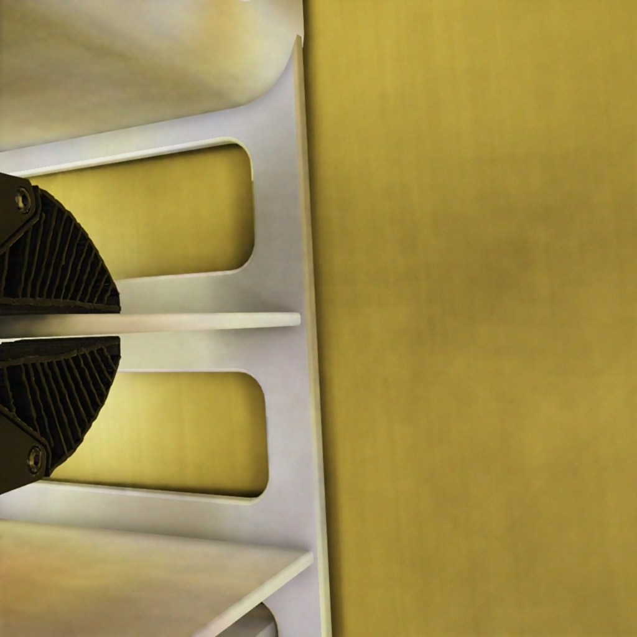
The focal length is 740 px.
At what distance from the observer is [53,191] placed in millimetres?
330

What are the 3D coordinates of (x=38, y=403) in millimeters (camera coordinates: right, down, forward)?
(-57, 17, 150)

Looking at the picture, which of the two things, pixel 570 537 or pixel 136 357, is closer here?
pixel 570 537

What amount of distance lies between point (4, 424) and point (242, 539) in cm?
15.6

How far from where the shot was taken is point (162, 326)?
193 millimetres

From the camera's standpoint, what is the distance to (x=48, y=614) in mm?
218

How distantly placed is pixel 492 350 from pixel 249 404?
0.10m

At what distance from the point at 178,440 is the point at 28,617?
0.10m

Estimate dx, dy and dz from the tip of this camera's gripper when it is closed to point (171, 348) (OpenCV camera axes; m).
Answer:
(0.006, 0.009, 0.096)

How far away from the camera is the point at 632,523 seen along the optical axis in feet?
0.78

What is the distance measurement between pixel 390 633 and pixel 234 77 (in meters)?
0.20

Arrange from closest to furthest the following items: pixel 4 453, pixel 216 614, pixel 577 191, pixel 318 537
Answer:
pixel 4 453 → pixel 216 614 → pixel 577 191 → pixel 318 537

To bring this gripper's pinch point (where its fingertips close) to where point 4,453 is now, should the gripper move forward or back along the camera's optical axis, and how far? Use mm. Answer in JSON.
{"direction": "back", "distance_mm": 57}

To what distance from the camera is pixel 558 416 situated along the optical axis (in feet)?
0.80

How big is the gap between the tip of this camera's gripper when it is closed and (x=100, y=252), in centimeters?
13.3

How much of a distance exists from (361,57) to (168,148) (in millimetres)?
81

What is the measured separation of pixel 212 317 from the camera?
21.4 centimetres

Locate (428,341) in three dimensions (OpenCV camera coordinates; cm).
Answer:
(3.9, 0.8, 26.2)

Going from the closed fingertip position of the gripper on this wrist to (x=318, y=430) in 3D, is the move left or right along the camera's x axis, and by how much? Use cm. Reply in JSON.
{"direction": "right", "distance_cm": 6.4}

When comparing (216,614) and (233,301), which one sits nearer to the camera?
(216,614)

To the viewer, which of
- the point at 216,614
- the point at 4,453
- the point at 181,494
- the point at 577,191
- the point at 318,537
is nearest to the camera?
the point at 4,453

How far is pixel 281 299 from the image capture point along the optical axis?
267 mm

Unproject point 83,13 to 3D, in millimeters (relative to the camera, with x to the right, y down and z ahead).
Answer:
(-61, -79, 193)

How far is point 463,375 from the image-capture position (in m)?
0.26

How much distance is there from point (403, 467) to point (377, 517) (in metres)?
0.02

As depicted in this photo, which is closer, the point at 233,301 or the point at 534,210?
the point at 534,210

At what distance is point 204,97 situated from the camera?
0.856 ft
